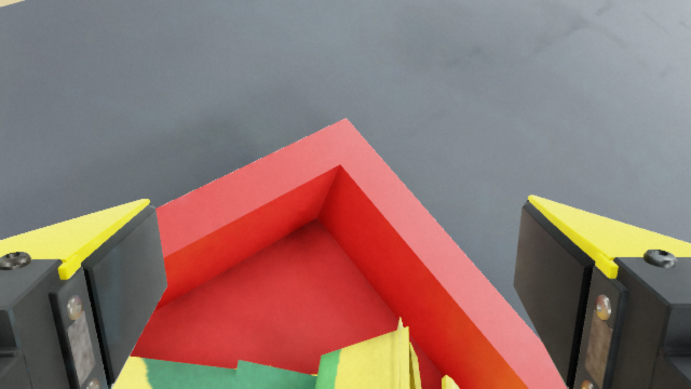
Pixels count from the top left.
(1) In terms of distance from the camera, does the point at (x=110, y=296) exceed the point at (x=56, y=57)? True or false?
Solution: false
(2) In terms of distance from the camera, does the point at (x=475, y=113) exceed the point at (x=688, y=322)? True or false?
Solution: true
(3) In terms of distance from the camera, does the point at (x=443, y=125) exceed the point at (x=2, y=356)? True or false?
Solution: true
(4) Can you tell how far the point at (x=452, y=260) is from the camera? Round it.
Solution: 0.26 m
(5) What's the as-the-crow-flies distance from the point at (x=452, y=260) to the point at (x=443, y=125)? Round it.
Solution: 0.15 m
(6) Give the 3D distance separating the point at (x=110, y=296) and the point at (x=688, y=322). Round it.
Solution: 0.08 m
